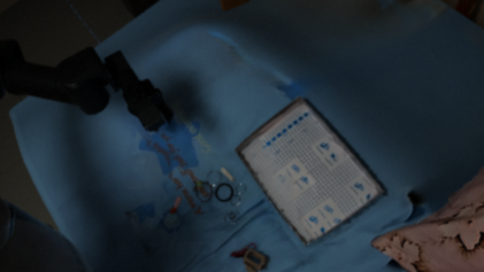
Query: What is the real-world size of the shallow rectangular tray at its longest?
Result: 0.360 meters
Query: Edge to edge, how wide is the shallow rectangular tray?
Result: 0.256 meters
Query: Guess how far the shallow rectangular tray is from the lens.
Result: 1.068 meters
